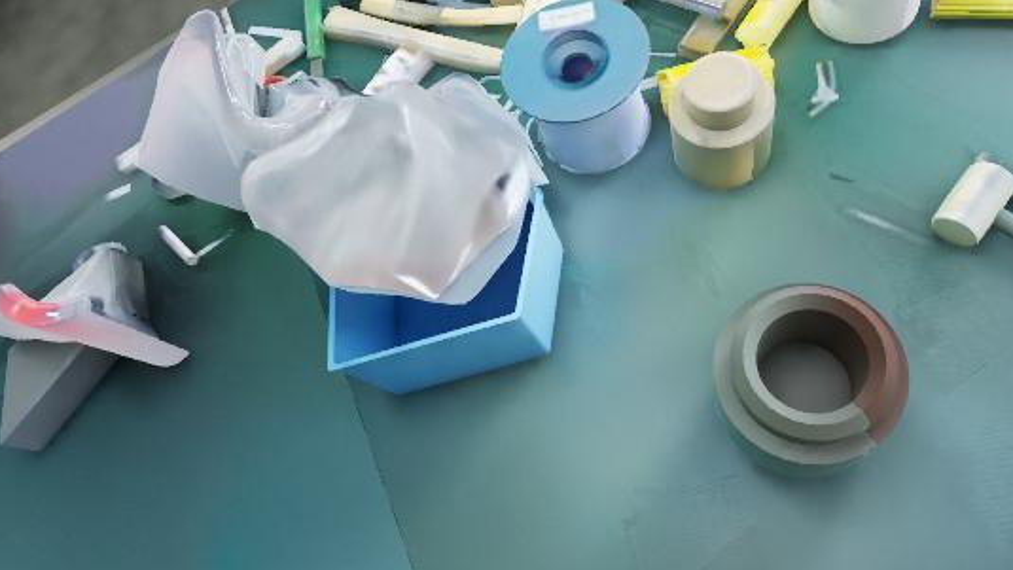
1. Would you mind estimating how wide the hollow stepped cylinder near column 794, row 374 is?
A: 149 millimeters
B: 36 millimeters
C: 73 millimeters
A
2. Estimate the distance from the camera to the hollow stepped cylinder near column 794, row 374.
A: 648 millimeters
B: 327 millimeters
A
